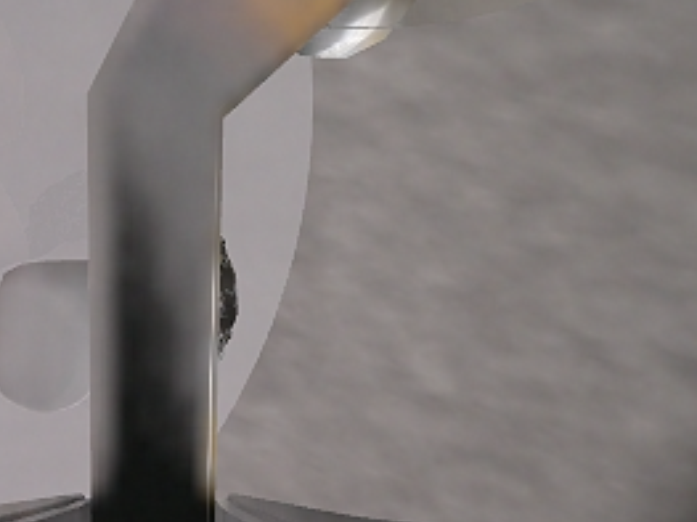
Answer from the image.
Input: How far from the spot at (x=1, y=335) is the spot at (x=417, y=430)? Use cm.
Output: Roughly 10.2 cm
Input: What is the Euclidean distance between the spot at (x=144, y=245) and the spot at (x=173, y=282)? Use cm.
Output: Roughly 0.4 cm
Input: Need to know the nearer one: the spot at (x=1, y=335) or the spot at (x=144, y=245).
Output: The spot at (x=144, y=245)
